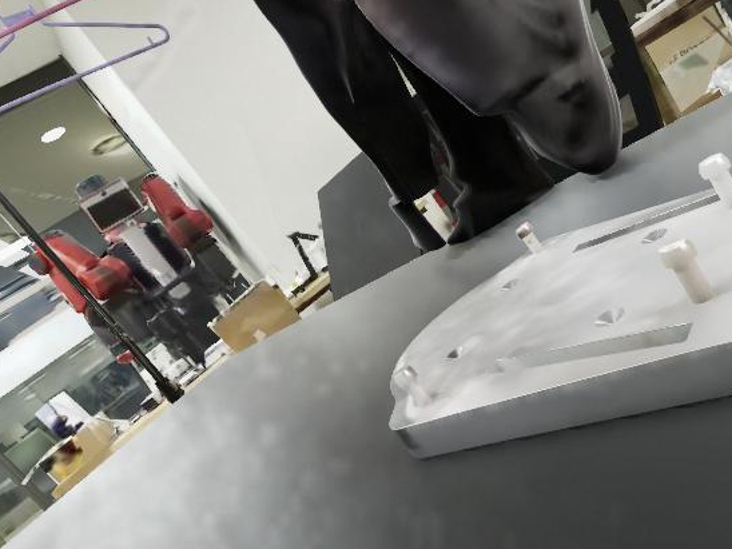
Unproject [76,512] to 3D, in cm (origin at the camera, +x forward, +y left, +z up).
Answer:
(82.0, 44.5, -36.8)

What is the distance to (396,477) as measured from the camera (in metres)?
0.256

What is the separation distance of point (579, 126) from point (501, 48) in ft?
0.313

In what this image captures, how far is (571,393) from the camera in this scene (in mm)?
188

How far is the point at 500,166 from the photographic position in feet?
1.930

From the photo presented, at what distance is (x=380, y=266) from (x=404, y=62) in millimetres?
757

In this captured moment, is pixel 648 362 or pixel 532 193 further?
pixel 532 193

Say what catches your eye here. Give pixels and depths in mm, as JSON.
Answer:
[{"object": "black garment", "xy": [498, 30], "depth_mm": 431}, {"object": "light purple coat hanger", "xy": [119, 24], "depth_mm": 945}]

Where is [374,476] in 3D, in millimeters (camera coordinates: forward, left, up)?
(273, -5, -109)

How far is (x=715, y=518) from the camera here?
126 mm

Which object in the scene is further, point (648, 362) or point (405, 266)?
point (405, 266)

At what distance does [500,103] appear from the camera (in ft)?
1.468

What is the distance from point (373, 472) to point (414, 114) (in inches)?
16.78

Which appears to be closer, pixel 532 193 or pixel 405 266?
pixel 532 193

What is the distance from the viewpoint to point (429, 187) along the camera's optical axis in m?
0.591

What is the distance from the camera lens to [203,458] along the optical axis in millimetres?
572

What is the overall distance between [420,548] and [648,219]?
0.207 m

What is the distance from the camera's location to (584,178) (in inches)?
21.41
